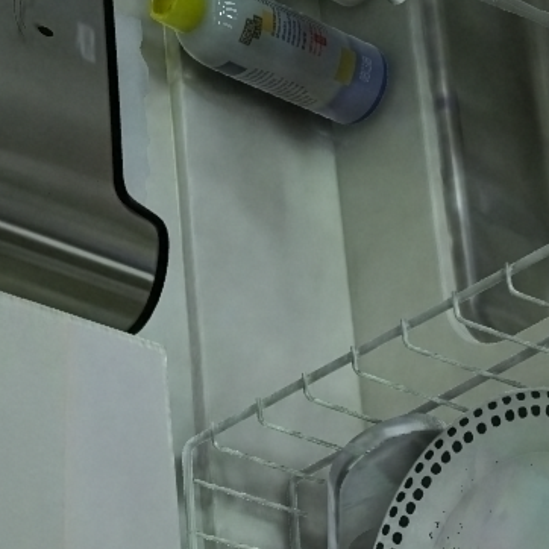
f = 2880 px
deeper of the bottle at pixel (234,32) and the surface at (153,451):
the bottle at pixel (234,32)
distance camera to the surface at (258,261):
2.08 m
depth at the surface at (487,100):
2.17 m
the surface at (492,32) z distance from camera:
2.21 m
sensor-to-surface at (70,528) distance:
1.40 m
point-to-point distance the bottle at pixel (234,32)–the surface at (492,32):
0.23 m
